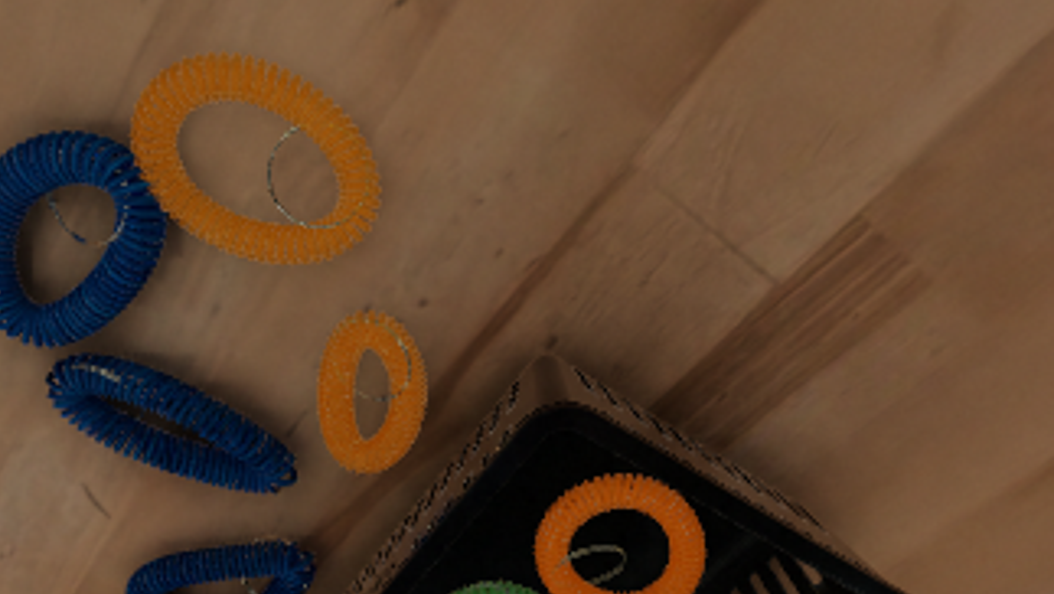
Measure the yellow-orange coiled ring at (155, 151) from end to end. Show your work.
Actual span ~ 5.0 cm
Edge pixels: (140, 96), (368, 223)
Apparent span = sqrt((368 - 140)**2 + (223 - 96)**2) = 261 px
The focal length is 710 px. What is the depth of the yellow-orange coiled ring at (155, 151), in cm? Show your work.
Depth = focal length * actual span / apparent span = 710 * 5.0 / 261 = 13.6 cm
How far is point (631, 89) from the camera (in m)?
0.143
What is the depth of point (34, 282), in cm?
17.1
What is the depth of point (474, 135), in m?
0.149
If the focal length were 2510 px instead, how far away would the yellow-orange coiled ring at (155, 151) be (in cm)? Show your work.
Depth = focal length * actual span / apparent span = 2510 * 5.0 / 261 = 48.1 cm
